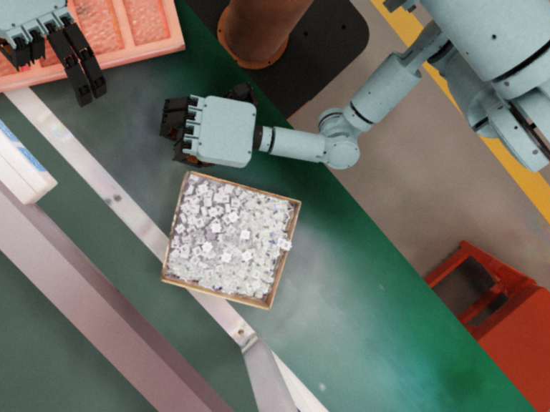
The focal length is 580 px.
(1) The red stool at column 516, row 344 nearer to the lens than the cardboard box at column 244, row 299? Return a boolean.
Solution: false
(2) Q: distance between point column 354, row 317 and the red stool at column 516, row 344? Report lengths in centimetres.
Solution: 61.4 cm
(3) point column 354, row 317 or the grey upright post at column 268, row 375 nearer to camera
Solution: the grey upright post at column 268, row 375
(4) Where along the depth axis is point column 319, row 36, counting from the camera? Report lengths in centimetres.
Solution: 157.8 cm
(5) Checking: how far is point column 372, row 229 from my camera right now? Report lengths in centimetres.
Solution: 114.1 cm
(6) For this image, determine the depth of point column 446, row 33. Report lengths in centimetres.
Solution: 66.7 cm
(7) For this image, determine the depth of point column 246, row 11. Report lengths in centimetres.
Solution: 114.0 cm
